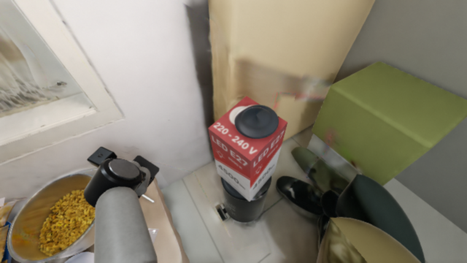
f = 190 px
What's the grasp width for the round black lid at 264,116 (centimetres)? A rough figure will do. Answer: The span of the round black lid at 264,116 from edge to edge is 10 cm.
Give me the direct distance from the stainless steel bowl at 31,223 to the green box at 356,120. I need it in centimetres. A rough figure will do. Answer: Measured point to point, the stainless steel bowl at 31,223 and the green box at 356,120 are 95 cm apart.
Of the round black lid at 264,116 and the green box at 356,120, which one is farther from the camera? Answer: Of the green box at 356,120 and the round black lid at 264,116, the one with the larger depth is the green box.
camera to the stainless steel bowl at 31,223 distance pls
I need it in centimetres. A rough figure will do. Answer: The estimated depth of the stainless steel bowl at 31,223 from the camera is 49 cm.
